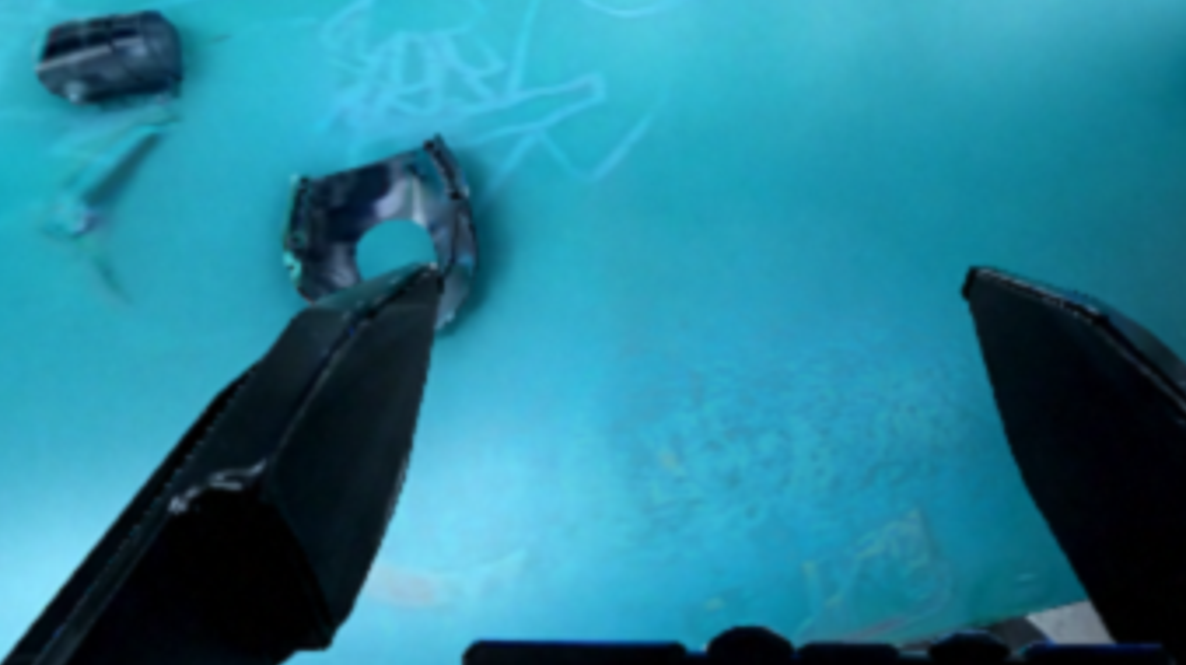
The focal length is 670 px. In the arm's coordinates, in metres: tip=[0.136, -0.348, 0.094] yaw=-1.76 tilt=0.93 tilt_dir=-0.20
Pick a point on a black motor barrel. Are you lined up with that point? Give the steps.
Black motor barrel: at (127, 64)
Where the gripper would land if lowered vertically: (665, 384)
Error right in the image ≈ -0.171 m
Error up in the image ≈ 0.099 m
Image right, in the arm's axes = (cos(yaw), sin(yaw)) = (cos(-1.76), sin(-1.76)) = (-0.188, -0.982)
Image up, in the arm's axes = (-sin(yaw), cos(yaw)) = (0.982, -0.188)
Move = error right · image right + error up · image up = -0.171 · (-0.188, -0.982) + 0.099 · (0.982, -0.188) = (0.129, 0.149) m
Target = tip + move = (0.136, -0.348) + (0.129, 0.149) = (0.265, -0.199) m
Length of the move = √(0.129² + 0.149²) = 0.197 m
Lined up (within 0.02 m)? 0.197 ≥ 0.02, so no
